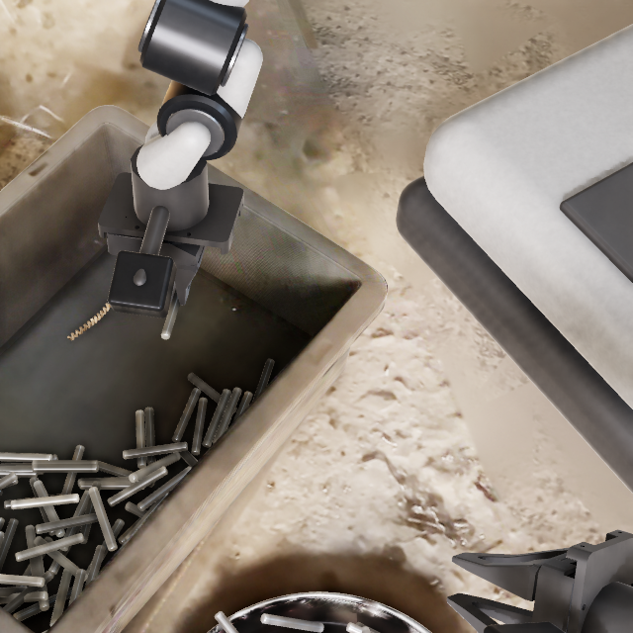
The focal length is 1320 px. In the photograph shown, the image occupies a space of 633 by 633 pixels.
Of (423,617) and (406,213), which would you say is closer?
(423,617)

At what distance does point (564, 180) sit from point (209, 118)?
299mm

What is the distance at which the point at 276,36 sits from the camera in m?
1.406

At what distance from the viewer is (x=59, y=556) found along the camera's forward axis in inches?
40.88

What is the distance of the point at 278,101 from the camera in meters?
1.352

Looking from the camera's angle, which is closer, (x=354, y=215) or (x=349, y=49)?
(x=354, y=215)

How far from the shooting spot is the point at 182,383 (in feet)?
3.770

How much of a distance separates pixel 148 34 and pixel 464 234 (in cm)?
35.7

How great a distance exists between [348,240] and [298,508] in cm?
28.6

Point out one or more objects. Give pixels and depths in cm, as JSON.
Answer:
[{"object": "grey rod", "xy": [163, 450], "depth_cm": 109.6}]

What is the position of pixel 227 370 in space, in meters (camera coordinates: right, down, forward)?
(-0.078, 0.047, 1.159)

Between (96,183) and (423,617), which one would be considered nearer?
(423,617)

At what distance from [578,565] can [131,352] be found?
55.4cm

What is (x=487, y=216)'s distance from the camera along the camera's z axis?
104.7cm

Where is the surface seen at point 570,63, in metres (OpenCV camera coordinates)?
(0.215, -0.214, 1.117)

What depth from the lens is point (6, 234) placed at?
3.626 ft

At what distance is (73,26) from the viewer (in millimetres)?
1400

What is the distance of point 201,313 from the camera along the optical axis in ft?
3.910
